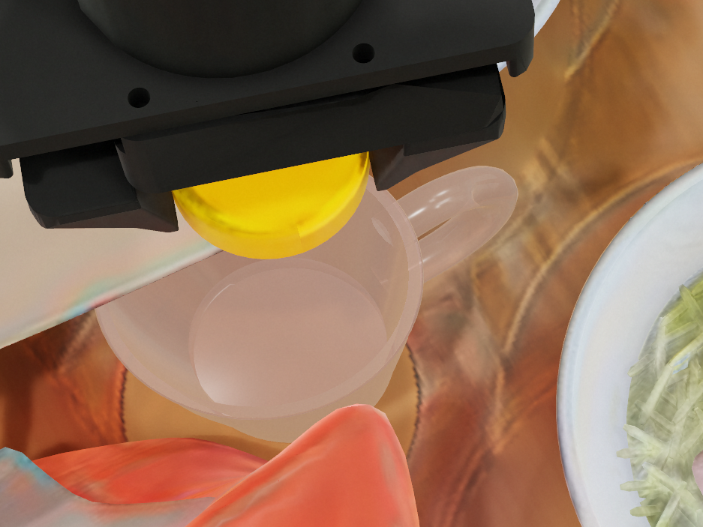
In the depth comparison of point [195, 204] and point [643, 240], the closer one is point [195, 204].
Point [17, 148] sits 0.422 meters from the camera.
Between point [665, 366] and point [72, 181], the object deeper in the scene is point [665, 366].
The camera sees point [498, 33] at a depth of 0.423 meters.
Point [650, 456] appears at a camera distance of 0.639 meters.
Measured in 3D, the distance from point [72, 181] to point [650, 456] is 0.241 meters.
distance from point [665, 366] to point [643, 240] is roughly 0.034 meters
